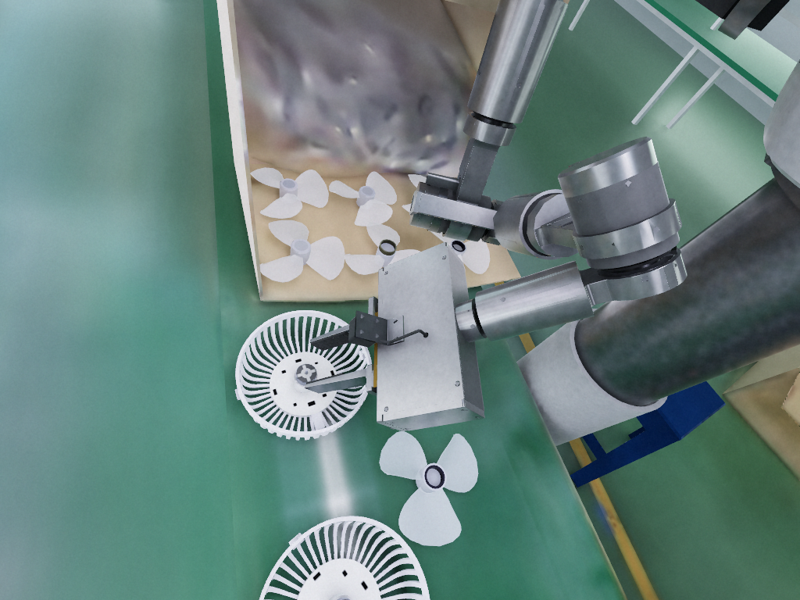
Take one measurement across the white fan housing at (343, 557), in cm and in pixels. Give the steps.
Actual size ≈ 13.1 cm
Edges: (279, 557), (416, 557)
Apparent size = 416 - 279 = 137 px
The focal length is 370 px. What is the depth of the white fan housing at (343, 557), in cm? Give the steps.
Distance = focal length · actual size / apparent size = 370 · 13.1 / 137 = 35.4 cm
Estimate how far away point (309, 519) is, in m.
0.413
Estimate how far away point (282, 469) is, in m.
0.432
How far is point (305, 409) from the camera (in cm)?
46.8
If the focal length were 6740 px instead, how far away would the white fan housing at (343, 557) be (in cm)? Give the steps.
Distance = focal length · actual size / apparent size = 6740 · 13.1 / 137 = 644.5 cm
